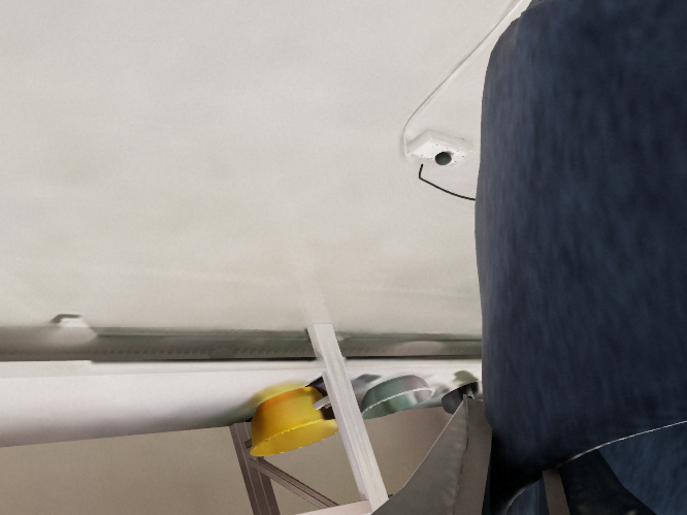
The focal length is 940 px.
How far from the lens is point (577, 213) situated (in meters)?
0.099

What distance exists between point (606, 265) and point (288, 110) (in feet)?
6.023

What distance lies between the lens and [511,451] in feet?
0.382

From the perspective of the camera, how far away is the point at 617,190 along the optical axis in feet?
0.303

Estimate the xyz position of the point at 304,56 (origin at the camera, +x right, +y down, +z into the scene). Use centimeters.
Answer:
(-6.8, -36.8, 174.4)

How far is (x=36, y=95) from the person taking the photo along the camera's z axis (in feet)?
5.351

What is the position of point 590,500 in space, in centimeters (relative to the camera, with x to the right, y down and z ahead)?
(2.6, 2.6, 9.8)

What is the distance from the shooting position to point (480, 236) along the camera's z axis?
0.137m

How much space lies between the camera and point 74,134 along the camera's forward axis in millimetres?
1767

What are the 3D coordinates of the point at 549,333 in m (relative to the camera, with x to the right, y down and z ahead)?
(0.023, 0.009, 0.105)

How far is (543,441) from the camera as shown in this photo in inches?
4.23

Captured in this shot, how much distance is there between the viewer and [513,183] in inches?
4.54

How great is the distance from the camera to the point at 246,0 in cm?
155.4
